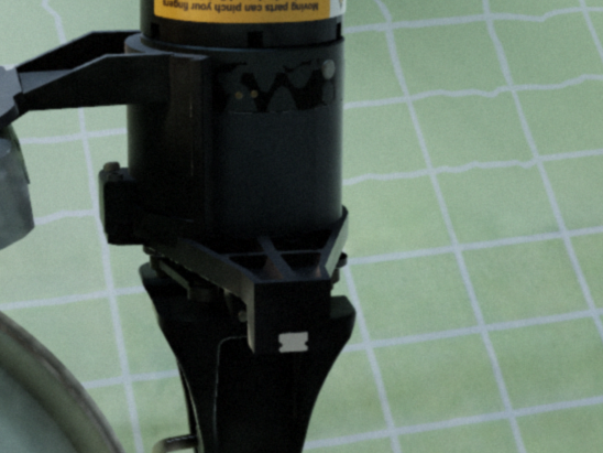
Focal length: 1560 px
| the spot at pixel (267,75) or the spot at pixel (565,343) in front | The spot at pixel (267,75). |
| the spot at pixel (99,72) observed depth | 41cm. |
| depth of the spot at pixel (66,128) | 66cm. |
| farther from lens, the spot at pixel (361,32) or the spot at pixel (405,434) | The spot at pixel (361,32). |
